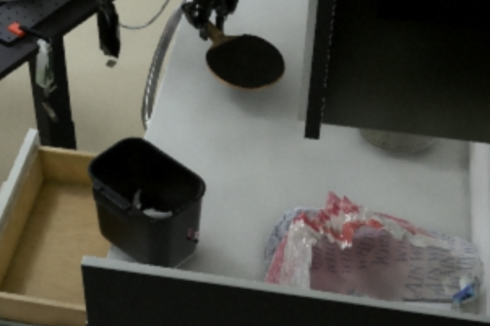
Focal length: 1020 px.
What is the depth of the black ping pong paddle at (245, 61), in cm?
213.0
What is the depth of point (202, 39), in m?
2.23
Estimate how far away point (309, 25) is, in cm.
122.6
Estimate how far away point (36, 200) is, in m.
2.12
